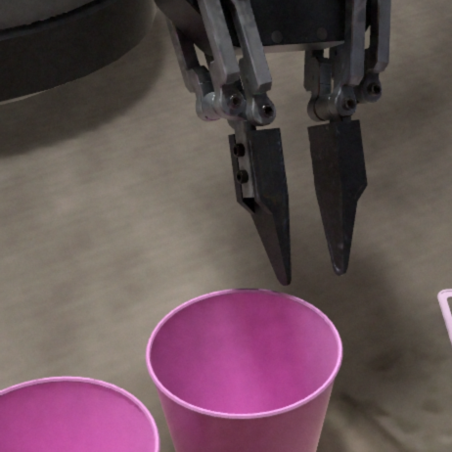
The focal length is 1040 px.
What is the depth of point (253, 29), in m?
0.374
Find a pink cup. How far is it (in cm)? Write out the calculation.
Location: (266, 357)
Edges: (147, 370), (338, 370)
Size in pixels = 338 − 147 = 191 px
Real size ≈ 7.8 cm
Depth = focal length × real size / size in pixels = 1040 × 7.8 / 191 = 42.5 cm
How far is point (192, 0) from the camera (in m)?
0.370
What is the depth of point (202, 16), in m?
0.370
